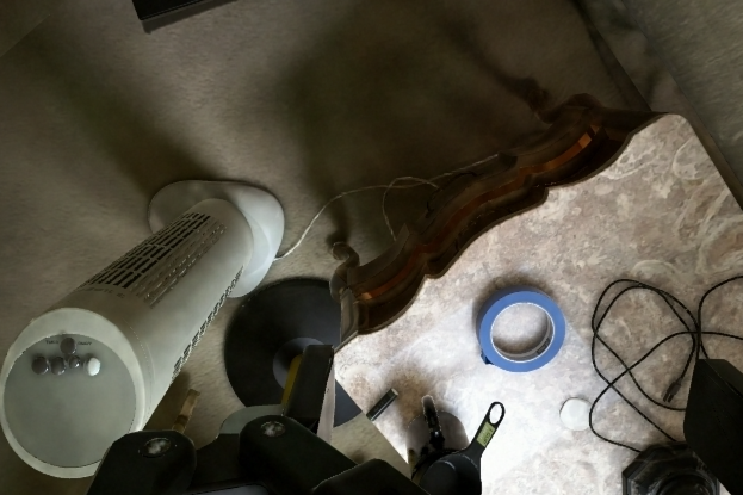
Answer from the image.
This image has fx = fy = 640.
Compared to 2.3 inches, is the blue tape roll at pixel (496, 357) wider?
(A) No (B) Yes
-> (B) Yes
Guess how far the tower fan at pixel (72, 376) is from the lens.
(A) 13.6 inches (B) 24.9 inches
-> (B) 24.9 inches
